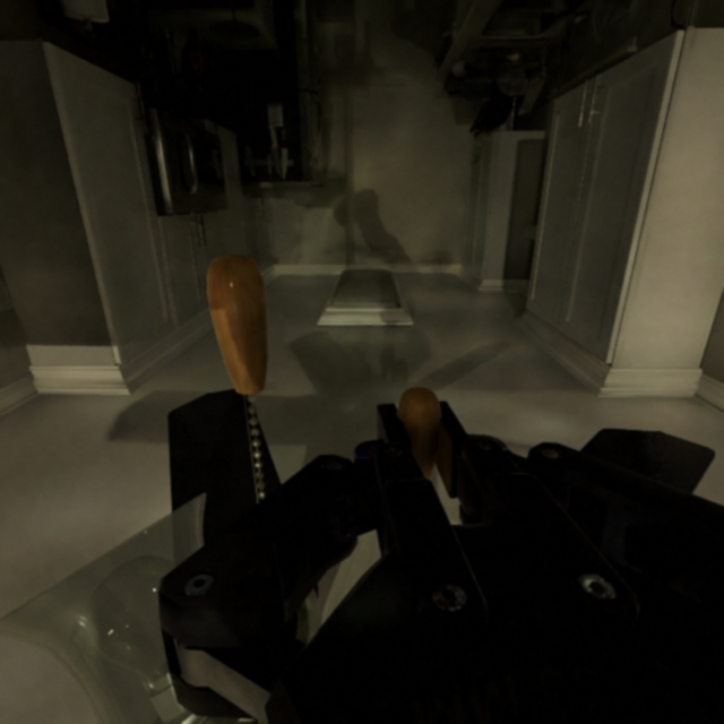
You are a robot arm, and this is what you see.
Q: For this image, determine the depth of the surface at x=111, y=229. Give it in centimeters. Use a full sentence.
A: The depth of the surface at x=111, y=229 is 146.3 centimeters.
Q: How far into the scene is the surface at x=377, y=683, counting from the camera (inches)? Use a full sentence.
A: The camera is separated from the surface at x=377, y=683 by 2.5 inches.
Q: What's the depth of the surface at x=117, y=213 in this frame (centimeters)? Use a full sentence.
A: Along the camera's viewing axis, the surface at x=117, y=213 is 149.5 centimeters out.
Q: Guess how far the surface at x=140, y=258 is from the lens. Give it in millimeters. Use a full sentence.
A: From the lens, the surface at x=140, y=258 is about 1651 millimeters away.
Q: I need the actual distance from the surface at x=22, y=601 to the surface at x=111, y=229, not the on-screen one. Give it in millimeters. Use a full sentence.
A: distance from the surface at x=22, y=601 to the surface at x=111, y=229 is roughly 1188 millimeters
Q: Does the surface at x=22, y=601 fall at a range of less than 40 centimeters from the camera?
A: No.
